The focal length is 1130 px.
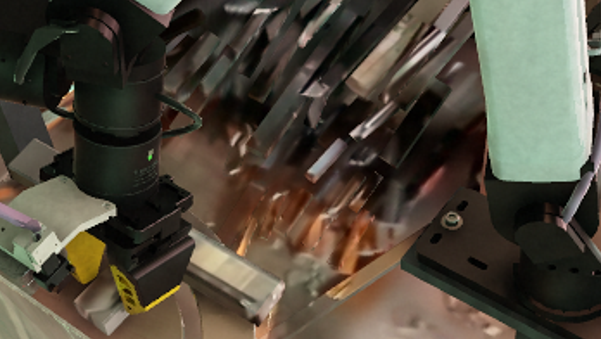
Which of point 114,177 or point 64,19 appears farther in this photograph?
point 114,177

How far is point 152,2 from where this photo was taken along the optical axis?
609 millimetres

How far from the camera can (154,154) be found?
2.378ft

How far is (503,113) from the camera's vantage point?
62.6cm

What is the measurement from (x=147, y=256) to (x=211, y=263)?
3.00 inches

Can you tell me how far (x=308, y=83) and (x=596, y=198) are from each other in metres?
1.092

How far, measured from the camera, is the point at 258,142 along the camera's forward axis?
167.3cm

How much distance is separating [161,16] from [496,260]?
1.011 feet

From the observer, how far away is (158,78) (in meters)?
0.694

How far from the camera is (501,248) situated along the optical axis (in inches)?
31.23

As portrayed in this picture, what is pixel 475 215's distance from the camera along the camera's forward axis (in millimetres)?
814

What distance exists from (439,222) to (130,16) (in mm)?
300

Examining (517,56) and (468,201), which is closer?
(517,56)

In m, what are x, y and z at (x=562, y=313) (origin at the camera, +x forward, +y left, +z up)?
(0.745, -0.170, -0.094)

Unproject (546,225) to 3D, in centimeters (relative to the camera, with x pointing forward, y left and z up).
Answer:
(65.9, -14.1, -3.2)

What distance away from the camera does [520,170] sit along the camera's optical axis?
64.8 cm

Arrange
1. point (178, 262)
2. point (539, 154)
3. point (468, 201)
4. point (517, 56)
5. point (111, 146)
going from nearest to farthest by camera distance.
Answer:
point (517, 56), point (539, 154), point (111, 146), point (178, 262), point (468, 201)
